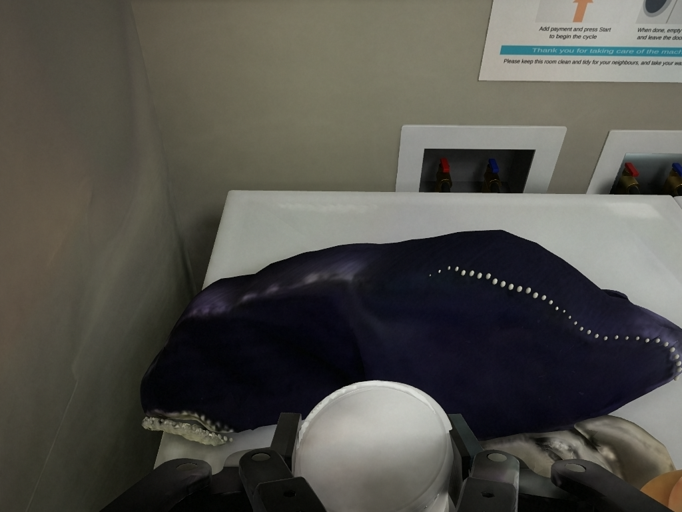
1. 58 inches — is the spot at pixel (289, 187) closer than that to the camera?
Yes
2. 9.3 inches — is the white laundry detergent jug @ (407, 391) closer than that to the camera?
Yes
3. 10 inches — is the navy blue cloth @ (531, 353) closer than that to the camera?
No
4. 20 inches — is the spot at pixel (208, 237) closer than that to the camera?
No
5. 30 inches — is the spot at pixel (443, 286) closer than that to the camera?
Yes
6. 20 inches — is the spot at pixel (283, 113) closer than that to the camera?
No
